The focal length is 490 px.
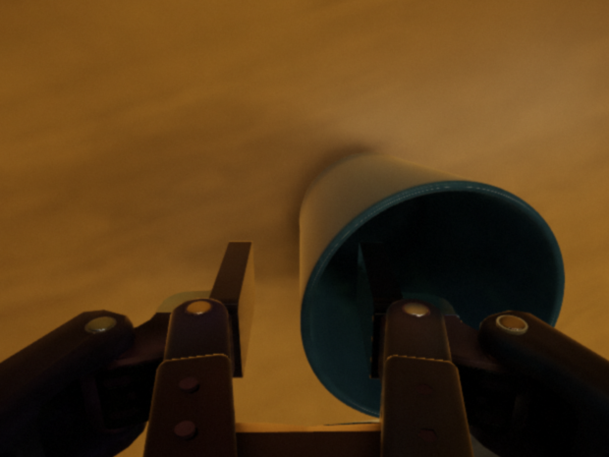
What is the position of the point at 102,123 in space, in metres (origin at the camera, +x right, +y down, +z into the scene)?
(-0.078, -0.040, 0.187)

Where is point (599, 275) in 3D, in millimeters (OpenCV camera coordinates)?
(150, 24, 247)

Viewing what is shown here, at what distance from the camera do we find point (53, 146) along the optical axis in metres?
0.19

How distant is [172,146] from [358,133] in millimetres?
76

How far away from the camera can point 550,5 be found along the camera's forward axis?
0.20 metres

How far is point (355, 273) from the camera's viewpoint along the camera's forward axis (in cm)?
21.9

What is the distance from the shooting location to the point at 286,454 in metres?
0.07

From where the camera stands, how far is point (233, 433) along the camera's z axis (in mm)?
66

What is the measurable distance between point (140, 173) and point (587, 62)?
0.19m

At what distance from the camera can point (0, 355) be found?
0.710ft

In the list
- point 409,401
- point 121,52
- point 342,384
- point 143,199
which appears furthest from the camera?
point 143,199

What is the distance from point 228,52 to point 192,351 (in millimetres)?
131

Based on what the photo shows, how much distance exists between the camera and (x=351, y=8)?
0.605 ft

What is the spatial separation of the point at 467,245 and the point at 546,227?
52mm

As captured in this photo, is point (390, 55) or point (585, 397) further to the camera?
point (390, 55)

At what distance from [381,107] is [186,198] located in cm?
8.9

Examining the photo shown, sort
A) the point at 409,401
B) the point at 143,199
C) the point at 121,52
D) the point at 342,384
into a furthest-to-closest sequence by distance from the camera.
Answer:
the point at 143,199 > the point at 121,52 > the point at 342,384 > the point at 409,401

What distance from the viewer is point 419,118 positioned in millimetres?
204

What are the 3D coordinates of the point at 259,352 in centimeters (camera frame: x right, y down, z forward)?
(-2.2, 6.0, 23.5)

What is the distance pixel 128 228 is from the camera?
203mm

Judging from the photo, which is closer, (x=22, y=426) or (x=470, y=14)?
(x=22, y=426)

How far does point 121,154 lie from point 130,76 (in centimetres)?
3.1
